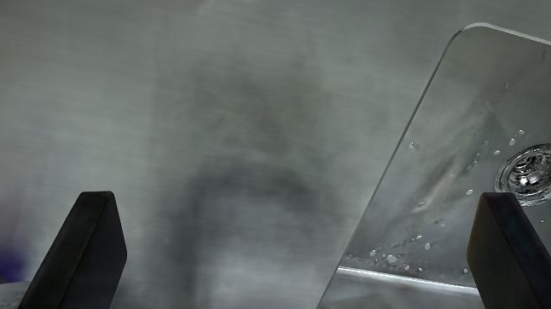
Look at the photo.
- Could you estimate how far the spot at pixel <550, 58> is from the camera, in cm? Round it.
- about 73 cm
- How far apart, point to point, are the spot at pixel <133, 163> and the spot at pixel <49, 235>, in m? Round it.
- about 0.13 m
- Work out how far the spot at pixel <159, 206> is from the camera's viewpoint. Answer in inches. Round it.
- about 21 in
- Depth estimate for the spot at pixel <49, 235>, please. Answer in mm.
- about 539 mm
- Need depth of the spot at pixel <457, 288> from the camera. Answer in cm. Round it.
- about 100 cm
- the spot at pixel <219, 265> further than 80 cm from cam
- no
